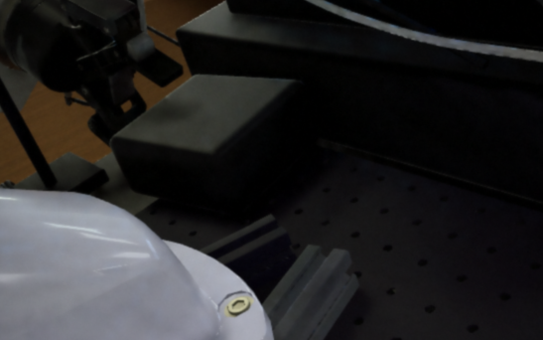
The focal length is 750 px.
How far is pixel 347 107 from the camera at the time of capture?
1.695 ft

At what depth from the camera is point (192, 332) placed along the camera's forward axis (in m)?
0.31

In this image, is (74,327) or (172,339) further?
(172,339)

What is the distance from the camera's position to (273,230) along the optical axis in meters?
0.43

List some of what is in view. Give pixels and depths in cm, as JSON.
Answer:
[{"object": "small black box", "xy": [202, 135], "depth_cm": 48.9}]

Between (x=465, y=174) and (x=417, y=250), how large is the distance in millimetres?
78

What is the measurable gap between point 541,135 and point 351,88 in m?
0.14

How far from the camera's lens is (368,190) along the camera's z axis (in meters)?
0.47

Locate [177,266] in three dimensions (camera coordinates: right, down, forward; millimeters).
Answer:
(-38, 39, 305)

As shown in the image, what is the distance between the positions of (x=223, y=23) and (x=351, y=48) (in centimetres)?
15.9

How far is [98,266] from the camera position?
10.90 inches

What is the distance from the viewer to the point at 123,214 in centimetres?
31.8

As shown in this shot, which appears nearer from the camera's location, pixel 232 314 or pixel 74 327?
pixel 74 327

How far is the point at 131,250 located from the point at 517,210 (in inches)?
8.85

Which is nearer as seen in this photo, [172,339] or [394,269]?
[172,339]

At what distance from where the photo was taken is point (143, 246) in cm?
29.5

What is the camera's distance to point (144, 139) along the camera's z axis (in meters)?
0.51

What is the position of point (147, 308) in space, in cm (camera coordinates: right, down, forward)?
(-4.8, 5.4, 29.0)
